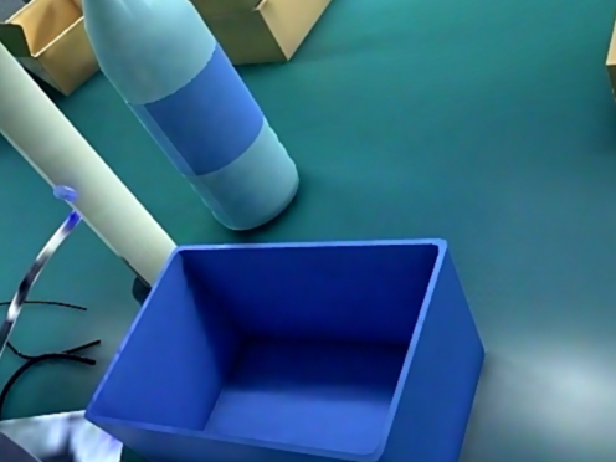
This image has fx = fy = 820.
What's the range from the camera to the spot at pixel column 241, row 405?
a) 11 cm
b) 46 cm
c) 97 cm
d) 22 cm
b
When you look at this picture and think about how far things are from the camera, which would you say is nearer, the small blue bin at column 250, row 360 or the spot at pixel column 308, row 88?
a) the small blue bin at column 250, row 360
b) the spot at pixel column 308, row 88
a
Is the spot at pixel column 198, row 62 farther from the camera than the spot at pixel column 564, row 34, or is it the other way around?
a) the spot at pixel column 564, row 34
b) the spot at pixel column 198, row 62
a
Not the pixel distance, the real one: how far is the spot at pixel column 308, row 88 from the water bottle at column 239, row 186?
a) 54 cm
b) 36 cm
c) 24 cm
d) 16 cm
d
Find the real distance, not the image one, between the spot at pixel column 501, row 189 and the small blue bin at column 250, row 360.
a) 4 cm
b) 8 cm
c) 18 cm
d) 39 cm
c
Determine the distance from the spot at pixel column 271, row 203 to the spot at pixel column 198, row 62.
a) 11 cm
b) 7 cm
a
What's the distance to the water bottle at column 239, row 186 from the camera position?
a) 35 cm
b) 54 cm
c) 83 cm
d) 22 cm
b
